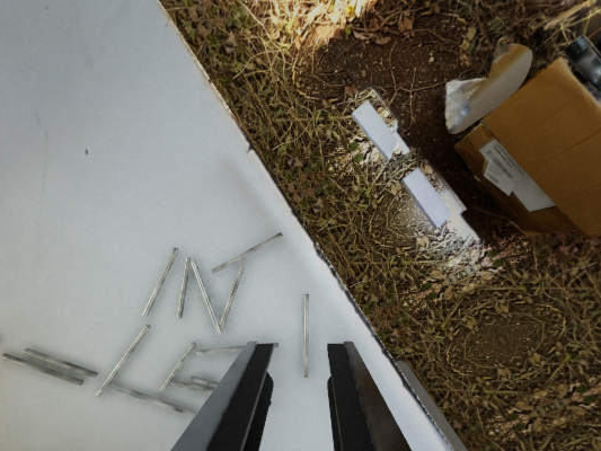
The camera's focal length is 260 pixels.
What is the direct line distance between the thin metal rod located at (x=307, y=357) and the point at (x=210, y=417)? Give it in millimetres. Looks like 83 millimeters.
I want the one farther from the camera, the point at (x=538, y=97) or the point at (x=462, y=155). The farther one is the point at (x=462, y=155).
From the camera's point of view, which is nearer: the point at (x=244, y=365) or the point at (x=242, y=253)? The point at (x=244, y=365), I think.
